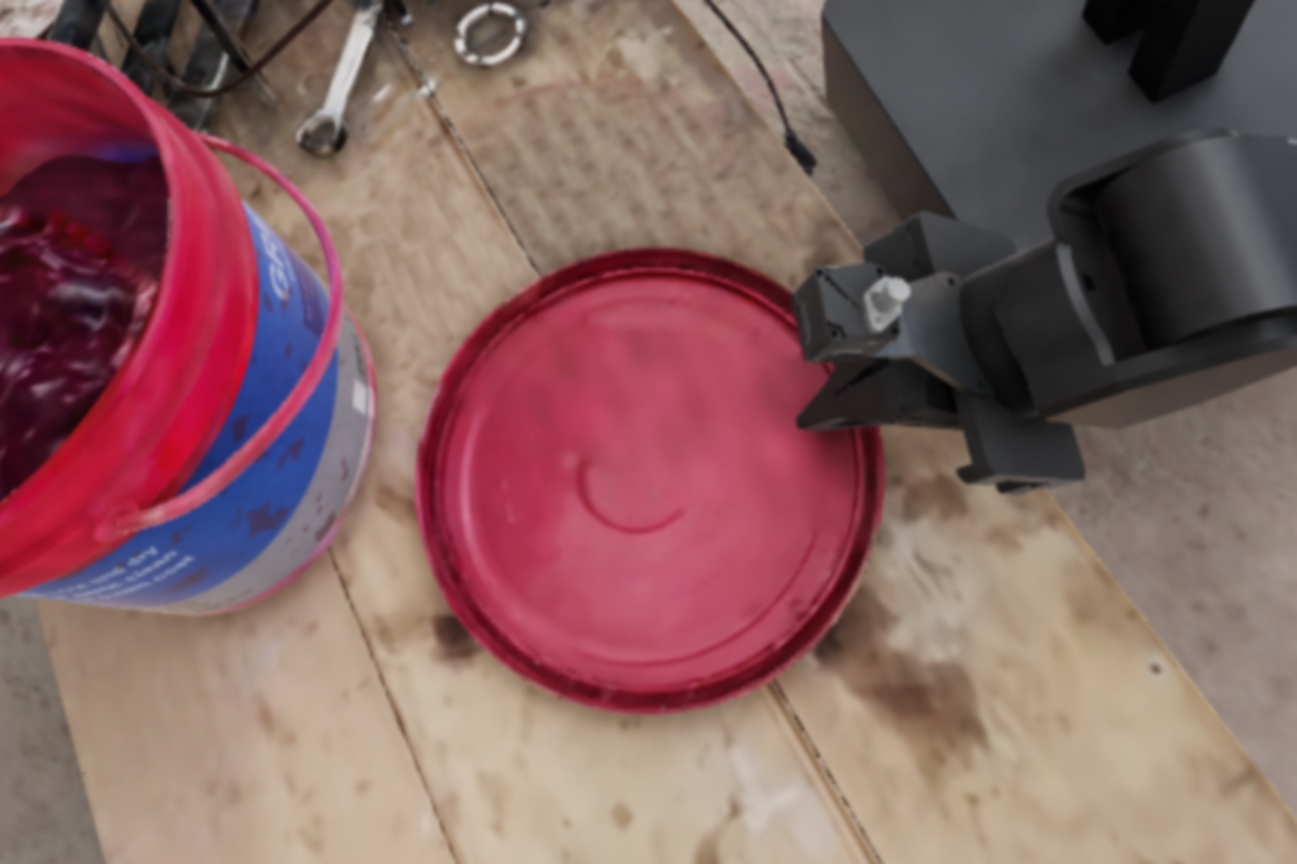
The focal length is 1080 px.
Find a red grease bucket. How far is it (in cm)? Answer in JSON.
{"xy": [77, 347], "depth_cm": 44.7}
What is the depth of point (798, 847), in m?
0.422
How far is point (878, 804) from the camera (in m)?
0.422
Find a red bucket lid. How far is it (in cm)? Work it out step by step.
Location: (601, 525)
Edge pixels: (515, 292), (772, 678)
Size in pixels = √((772 − 515)² + (678 − 292)²) = 464 px
True size ≈ 21.5 cm
Depth = focal length × true size / size in pixels = 1080 × 21.5 / 464 = 50.0 cm
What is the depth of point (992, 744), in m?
0.422
